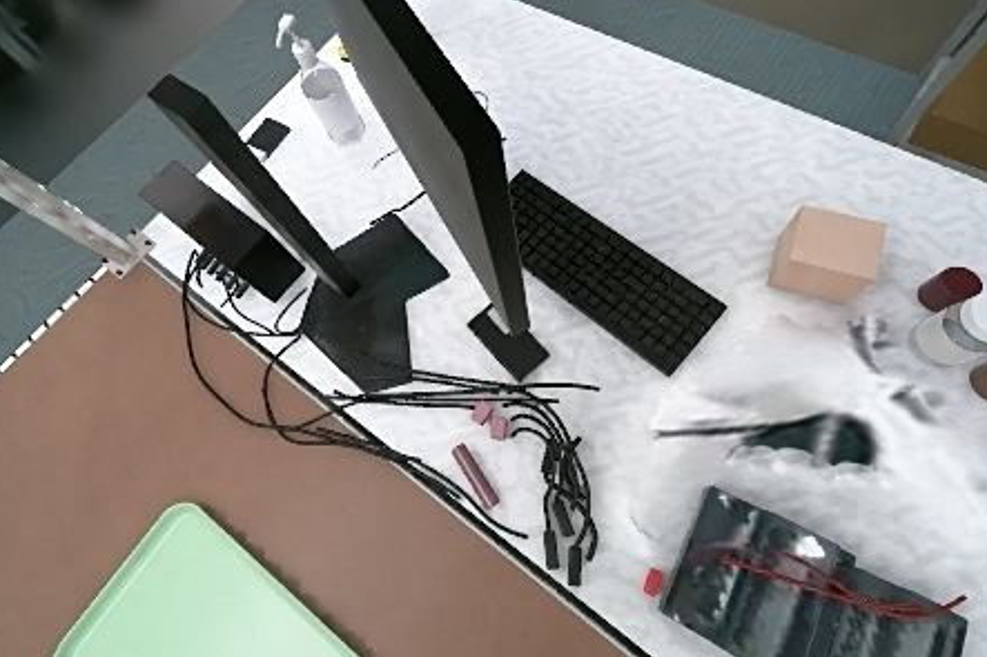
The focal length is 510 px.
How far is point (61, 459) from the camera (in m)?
0.79
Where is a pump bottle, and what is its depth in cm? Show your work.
Location: (330, 94)
Edges: (281, 17), (356, 142)
Size in the image = sqrt((356 - 281)^2 + (142 - 17)^2) = 146 px
True size: about 22.8 cm
Distance from the camera = focal length * true size / size in the image = 510 * 22.8 / 146 = 79.6 cm
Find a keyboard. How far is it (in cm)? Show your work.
Location: (604, 286)
Edges: (575, 309), (623, 237)
Size in the image = sqrt((623 - 575)^2 + (309 - 237)^2) = 87 px
True size: about 13.4 cm
Distance from the camera = focal length * true size / size in the image = 510 * 13.4 / 87 = 78.6 cm
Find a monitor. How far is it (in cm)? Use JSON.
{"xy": [437, 108], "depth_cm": 33.5}
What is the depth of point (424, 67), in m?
0.35
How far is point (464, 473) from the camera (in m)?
0.68
